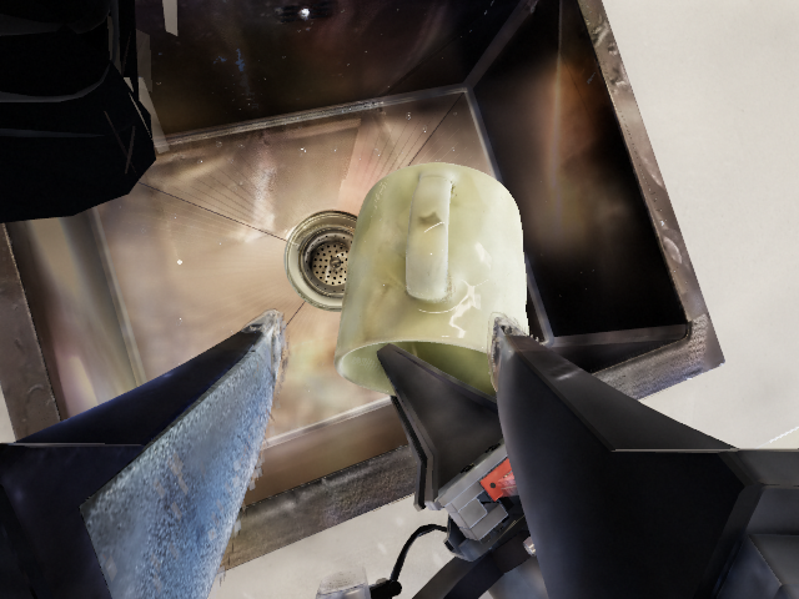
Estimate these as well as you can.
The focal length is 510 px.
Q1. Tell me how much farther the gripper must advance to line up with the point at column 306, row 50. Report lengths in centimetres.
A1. 40.9

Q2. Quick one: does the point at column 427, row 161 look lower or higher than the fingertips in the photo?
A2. Higher

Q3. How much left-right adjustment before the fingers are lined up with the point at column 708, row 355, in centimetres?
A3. right by 25.9

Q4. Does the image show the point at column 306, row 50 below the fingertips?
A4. No

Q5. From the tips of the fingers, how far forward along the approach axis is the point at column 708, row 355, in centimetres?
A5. 24.7

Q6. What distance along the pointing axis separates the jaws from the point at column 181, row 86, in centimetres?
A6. 38.9

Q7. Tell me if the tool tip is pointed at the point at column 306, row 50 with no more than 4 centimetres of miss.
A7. No

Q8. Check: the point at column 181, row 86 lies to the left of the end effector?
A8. Yes

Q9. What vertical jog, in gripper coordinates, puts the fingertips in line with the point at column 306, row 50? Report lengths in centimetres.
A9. up by 4.5

